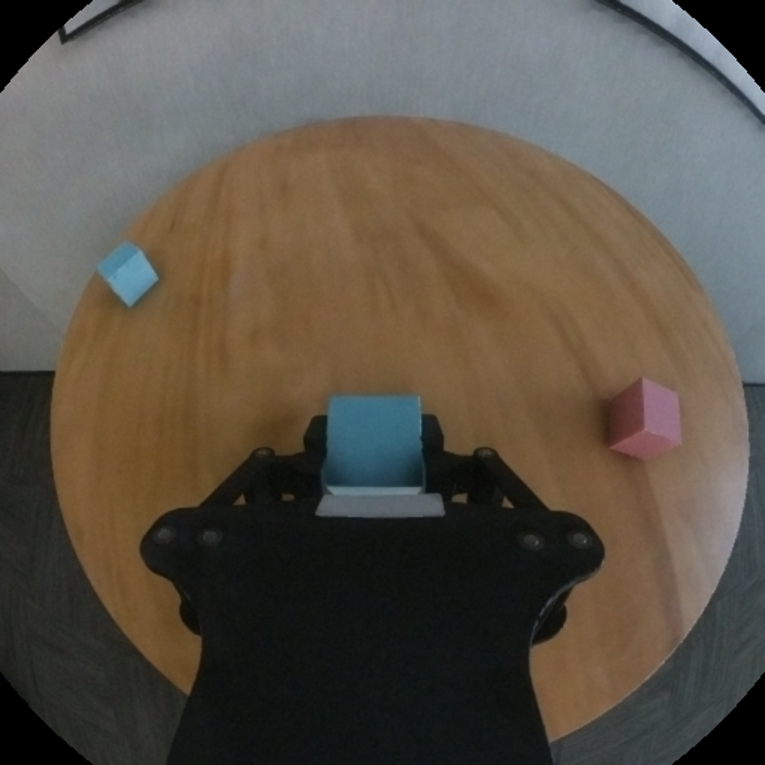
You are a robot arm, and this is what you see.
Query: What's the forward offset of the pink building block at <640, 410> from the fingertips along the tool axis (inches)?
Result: 0.5 inches
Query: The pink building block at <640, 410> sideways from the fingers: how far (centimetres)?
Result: 12.8 centimetres to the right
